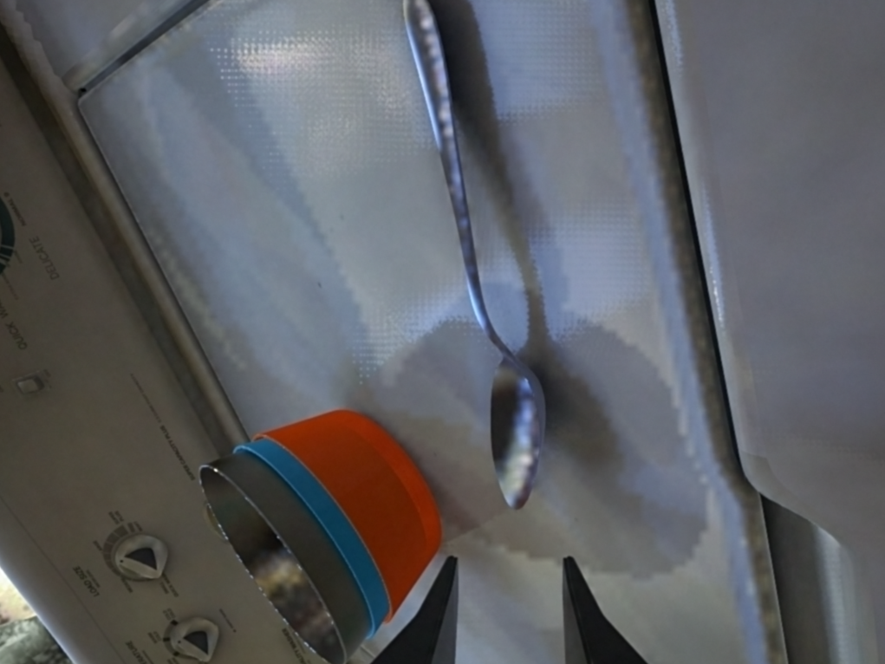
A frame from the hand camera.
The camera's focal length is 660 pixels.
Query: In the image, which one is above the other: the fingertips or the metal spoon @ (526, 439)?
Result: the metal spoon @ (526, 439)
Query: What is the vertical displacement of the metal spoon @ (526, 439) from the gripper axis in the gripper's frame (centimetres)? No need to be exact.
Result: up: 2
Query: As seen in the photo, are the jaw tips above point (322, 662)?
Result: yes
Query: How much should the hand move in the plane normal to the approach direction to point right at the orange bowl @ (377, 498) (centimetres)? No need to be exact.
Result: left: 6 / down: 3
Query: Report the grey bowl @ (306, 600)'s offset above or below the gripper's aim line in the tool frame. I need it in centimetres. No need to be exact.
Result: down: 12
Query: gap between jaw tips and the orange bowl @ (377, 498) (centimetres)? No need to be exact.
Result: 14
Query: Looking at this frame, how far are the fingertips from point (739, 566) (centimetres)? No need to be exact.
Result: 7
